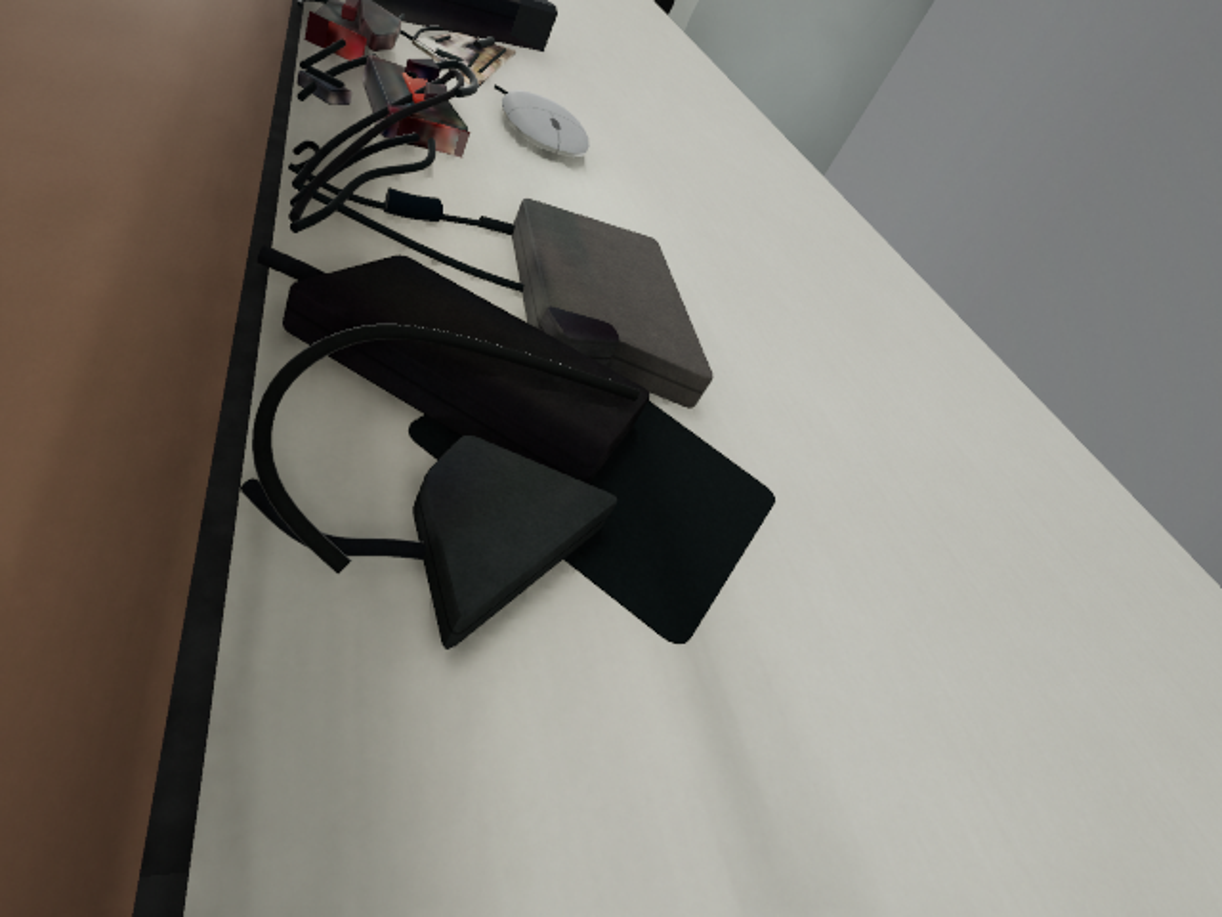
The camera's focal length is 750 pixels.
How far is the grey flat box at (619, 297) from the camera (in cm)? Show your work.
Actual size: about 15.0 cm
Edges: (512, 235), (700, 343)
Size in pixels = sqrt((700 - 512)^2 + (343 - 235)^2) = 217 px
Depth = focal length * actual size / size in pixels = 750 * 15.0 / 217 = 51.8 cm
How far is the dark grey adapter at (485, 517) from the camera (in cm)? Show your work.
Actual size: about 6.2 cm
Edges: (439, 459), (536, 580)
Size in pixels = sqrt((536 - 439)^2 + (580 - 459)^2) = 155 px
Depth = focal length * actual size / size in pixels = 750 * 6.2 / 155 = 30.0 cm
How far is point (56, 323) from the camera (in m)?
0.297
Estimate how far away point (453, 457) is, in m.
0.306
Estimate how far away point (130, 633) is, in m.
0.215
